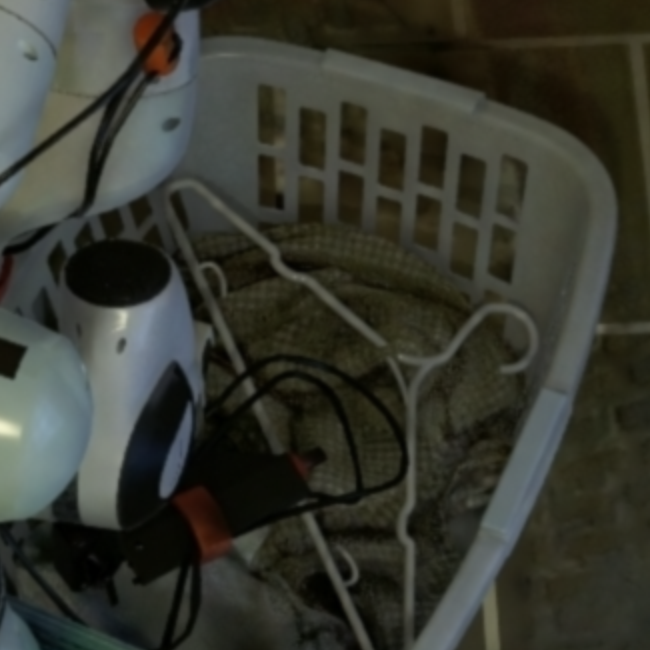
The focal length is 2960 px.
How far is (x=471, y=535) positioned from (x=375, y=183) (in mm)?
283

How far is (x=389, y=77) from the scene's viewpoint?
7.320 ft

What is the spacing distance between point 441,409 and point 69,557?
14.17 inches

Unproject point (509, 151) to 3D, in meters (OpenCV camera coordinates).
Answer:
(0.137, -0.130, 2.215)

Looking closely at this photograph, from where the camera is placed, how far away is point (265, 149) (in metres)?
2.311

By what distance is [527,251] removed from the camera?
7.447 ft

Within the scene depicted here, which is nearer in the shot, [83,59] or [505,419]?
[83,59]

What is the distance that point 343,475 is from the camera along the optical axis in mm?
2224

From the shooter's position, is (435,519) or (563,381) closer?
(563,381)

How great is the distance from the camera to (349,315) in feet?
7.382

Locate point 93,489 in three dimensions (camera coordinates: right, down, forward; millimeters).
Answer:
(-144, 102, 1837)

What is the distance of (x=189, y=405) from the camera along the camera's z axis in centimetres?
189.0

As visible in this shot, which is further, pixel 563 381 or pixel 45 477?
pixel 563 381

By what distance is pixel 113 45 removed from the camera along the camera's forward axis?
1.709 m

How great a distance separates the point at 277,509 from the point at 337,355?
313 millimetres

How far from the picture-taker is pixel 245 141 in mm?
2309

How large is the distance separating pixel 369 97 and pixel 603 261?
0.779 ft

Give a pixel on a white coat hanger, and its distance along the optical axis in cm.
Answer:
(337, 579), 217.8 cm

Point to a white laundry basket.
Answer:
(557, 187)
